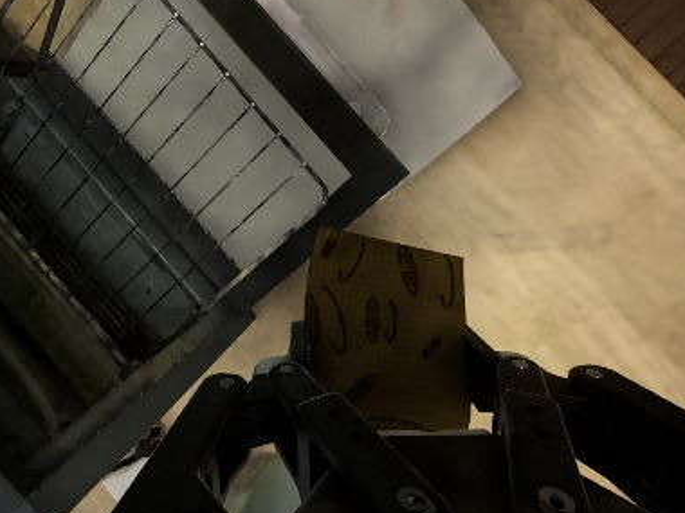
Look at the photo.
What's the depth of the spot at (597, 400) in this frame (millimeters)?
114
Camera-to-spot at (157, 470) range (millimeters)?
75
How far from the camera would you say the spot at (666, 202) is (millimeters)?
262
